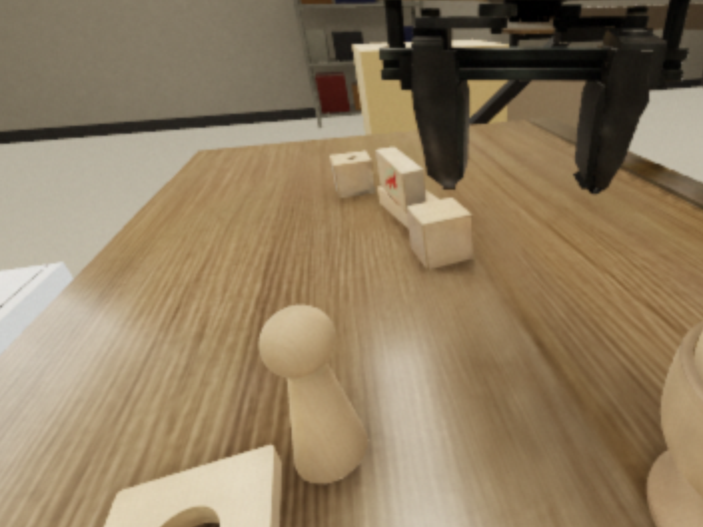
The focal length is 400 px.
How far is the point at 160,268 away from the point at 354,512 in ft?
0.675

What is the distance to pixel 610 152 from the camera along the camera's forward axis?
0.114 m

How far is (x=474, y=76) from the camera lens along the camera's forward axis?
127 millimetres

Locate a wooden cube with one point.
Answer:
(454, 234)

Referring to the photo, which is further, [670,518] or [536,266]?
[536,266]

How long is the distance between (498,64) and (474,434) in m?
0.130

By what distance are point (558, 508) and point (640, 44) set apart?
142 millimetres

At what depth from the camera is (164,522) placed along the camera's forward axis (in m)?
0.133

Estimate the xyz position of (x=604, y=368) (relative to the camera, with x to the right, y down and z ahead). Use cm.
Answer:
(10.5, 4.4, 14.5)

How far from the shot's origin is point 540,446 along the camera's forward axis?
12.7 cm

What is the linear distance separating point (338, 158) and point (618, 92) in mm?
256

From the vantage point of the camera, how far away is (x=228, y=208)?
0.357 m

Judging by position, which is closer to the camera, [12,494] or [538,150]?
[12,494]

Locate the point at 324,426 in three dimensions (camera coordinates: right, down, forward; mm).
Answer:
(-5, 49, 130)

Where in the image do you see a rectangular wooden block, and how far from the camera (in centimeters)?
[410, 174], 25.3 centimeters

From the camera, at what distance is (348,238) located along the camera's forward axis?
0.281 meters

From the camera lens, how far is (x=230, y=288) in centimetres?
25.2

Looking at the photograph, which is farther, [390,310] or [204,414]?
[390,310]

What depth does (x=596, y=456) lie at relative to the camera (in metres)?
0.118
